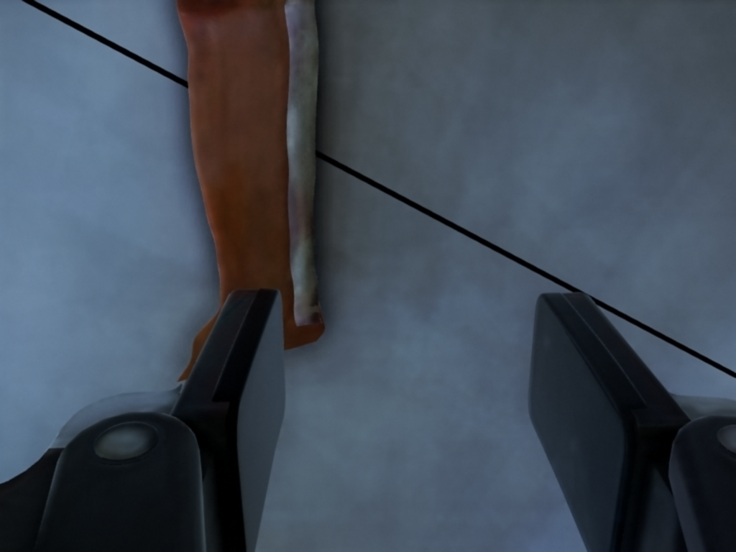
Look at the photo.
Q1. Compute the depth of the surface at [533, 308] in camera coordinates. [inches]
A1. Its depth is about 6in.

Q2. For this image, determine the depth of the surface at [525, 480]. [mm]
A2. Estimated at 177mm.

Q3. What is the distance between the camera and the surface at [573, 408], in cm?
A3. 8cm.

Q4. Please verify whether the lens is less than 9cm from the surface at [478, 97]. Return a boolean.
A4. false

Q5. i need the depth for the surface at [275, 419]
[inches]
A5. That's 4in.

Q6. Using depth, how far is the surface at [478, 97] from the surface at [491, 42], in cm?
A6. 1cm or so.

